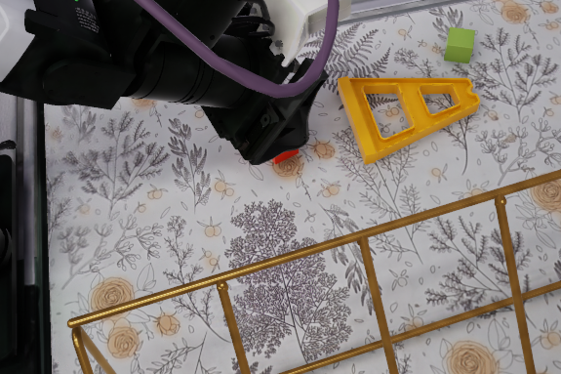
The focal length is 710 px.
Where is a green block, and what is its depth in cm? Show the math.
Pixel: (461, 46)
Edge pixels: (457, 62), (461, 28)
Size in the image = sqrt((461 - 457)^2 + (62 - 28)^2) = 34 px
Real size: about 3.5 cm
Distance = focal length * real size / size in the image = 710 * 3.5 / 34 = 73.1 cm
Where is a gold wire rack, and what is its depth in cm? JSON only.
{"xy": [95, 352], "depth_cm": 42.6}
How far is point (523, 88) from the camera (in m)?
0.718
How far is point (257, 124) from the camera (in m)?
0.576
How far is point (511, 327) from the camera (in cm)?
58.4
